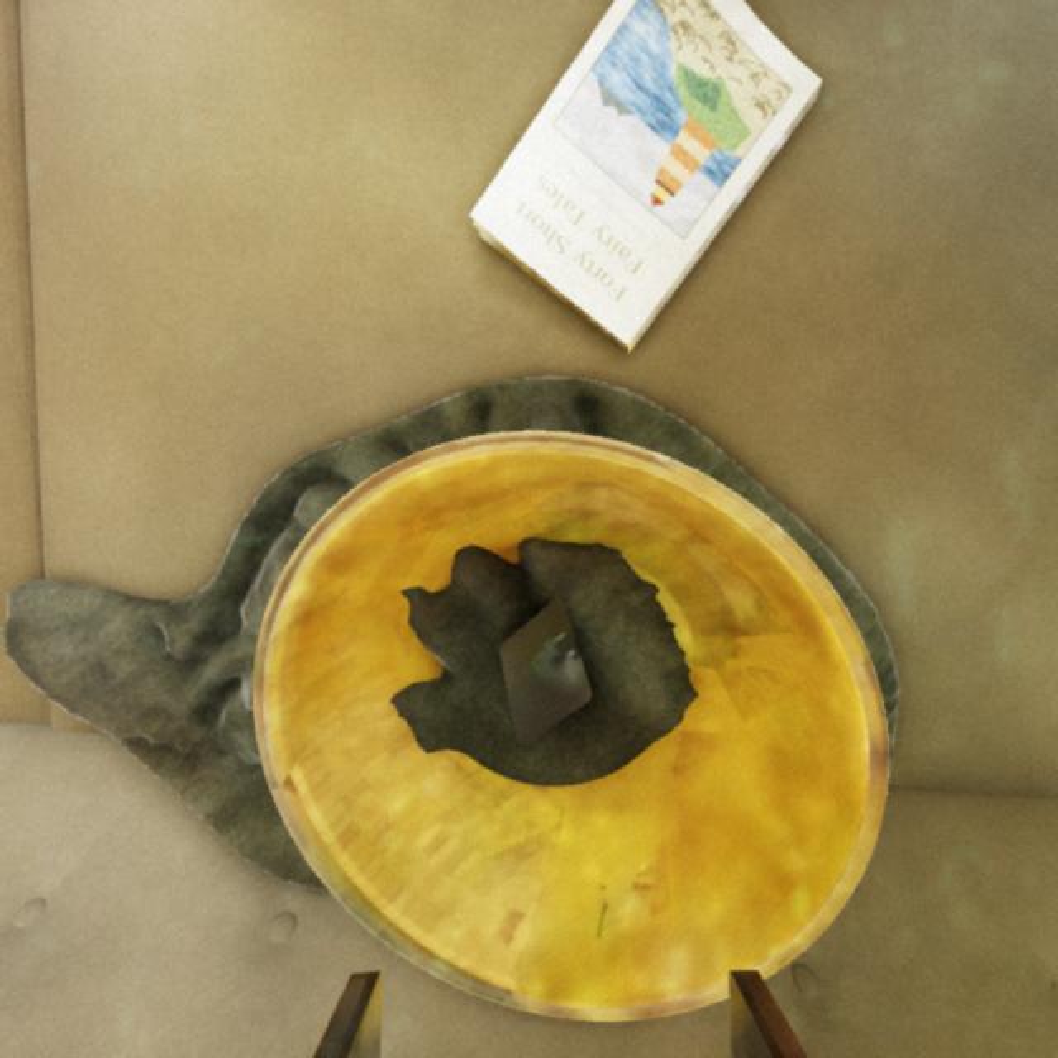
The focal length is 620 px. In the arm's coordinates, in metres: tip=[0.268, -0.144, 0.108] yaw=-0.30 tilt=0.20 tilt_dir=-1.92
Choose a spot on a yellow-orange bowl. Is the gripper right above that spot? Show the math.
Yellow-orange bowl: pixel (500, 924)
Spot straight below the gripper: (542, 689)
Error right in the picture ≈ -0.023 m
Error up in the picture ≈ -0.120 m
Picture right, in the arm's axes = (cos(yaw), sin(yaw)) = (cos(-0.30), sin(-0.30)) = (0.955, -0.296)
Picture up, in the arm's axes = (-sin(yaw), cos(yaw)) = (0.296, 0.955)
Move = error right × picture right + error up × picture up = -0.023 × (0.955, -0.296) + (-0.120) × (0.296, 0.955) = (-0.057, -0.108) m
Goal = tip + move = (0.268, -0.144) + (-0.057, -0.108) = (0.211, -0.252) m
Length of the move = √((-0.057)² + (-0.108)²) = 0.122 m
Lined up (within 0.02 m)? 0.122 ≥ 0.02, so no
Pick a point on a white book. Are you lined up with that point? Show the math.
White book: pixel (657, 118)
Spot straight below the gripper: (542, 689)
Error right in the picture ≈ 0.070 m
Error up in the picture ≈ 0.332 m
Picture right, in the arm's axes = (cos(yaw), sin(yaw)) = (cos(-0.30), sin(-0.30)) = (0.955, -0.296)
Picture up, in the arm's axes = (-sin(yaw), cos(yaw)) = (0.296, 0.955)
Move = error right × picture right + error up × picture up = 0.070 × (0.955, -0.296) + 0.332 × (0.296, 0.955) = (0.165, 0.296) m
Goal = tip + move = (0.268, -0.144) + (0.165, 0.296) = (0.433, 0.152) m
Length of the move = √(0.165² + 0.296²) = 0.339 m
Lined up (within 0.02 m)? 0.339 ≥ 0.02, so no
